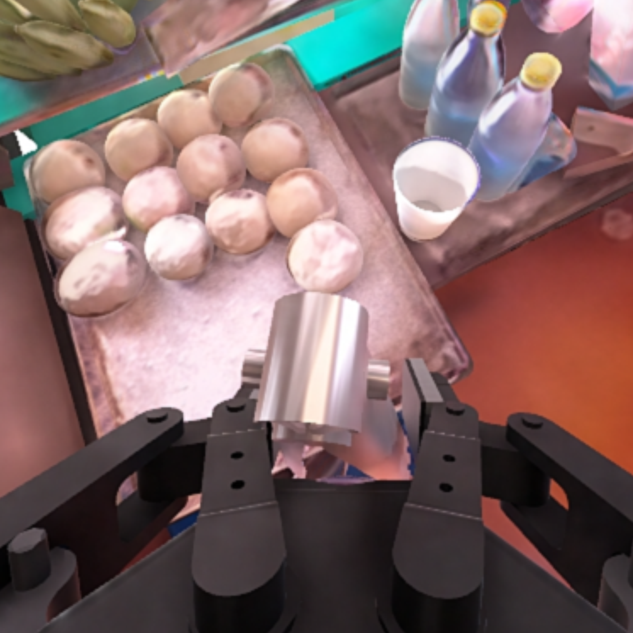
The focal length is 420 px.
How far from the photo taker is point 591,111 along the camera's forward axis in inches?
17.85

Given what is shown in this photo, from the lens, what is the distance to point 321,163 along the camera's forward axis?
0.477 m

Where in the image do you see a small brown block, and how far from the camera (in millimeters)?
[596, 151], 439 millimeters

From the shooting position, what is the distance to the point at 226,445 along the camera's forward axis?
0.090 metres

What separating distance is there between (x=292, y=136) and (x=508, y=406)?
1.343 ft

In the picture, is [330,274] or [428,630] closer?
[428,630]

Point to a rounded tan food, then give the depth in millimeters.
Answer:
(72, 170), 467 millimeters

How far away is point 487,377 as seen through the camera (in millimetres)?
517

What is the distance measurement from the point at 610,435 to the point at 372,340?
32.4 cm

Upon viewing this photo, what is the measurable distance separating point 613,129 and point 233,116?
0.442m

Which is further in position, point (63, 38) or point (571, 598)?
point (63, 38)

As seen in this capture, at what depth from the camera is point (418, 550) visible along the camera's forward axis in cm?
5.9

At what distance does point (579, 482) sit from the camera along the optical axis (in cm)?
8.3

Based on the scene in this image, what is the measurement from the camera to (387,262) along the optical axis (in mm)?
442

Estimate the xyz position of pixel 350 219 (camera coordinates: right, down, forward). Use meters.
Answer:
(0.039, -0.109, 0.458)

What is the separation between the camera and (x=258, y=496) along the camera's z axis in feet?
0.245

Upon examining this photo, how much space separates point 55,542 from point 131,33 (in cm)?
45.4

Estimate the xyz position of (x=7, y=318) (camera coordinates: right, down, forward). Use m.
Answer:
(-0.298, -0.001, 0.441)

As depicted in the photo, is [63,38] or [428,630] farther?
[63,38]
